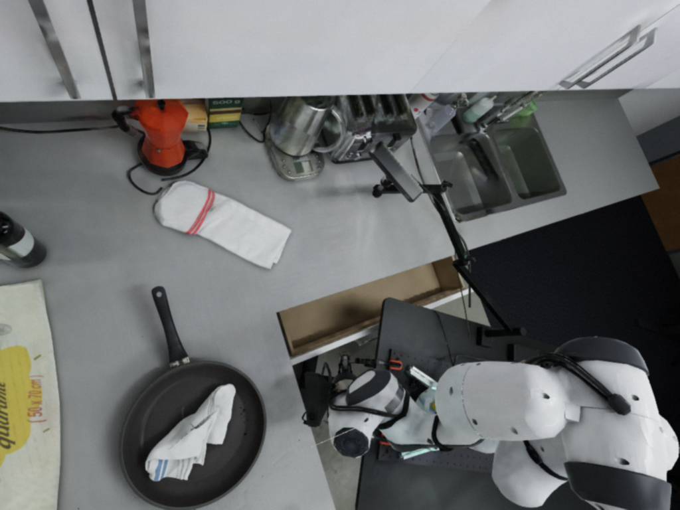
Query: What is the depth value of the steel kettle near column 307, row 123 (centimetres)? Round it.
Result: Approximately 97 cm
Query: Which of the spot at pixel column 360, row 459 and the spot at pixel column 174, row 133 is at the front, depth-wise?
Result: The spot at pixel column 174, row 133
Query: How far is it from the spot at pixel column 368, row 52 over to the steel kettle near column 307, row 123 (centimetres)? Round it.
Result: Approximately 43 cm
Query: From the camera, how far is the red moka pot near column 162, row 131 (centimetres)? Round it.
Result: Approximately 78 cm
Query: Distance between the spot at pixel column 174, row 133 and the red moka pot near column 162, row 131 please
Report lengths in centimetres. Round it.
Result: Approximately 3 cm
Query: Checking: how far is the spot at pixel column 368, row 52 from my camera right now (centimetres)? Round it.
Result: Approximately 56 cm
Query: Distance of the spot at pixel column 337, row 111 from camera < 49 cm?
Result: Nope
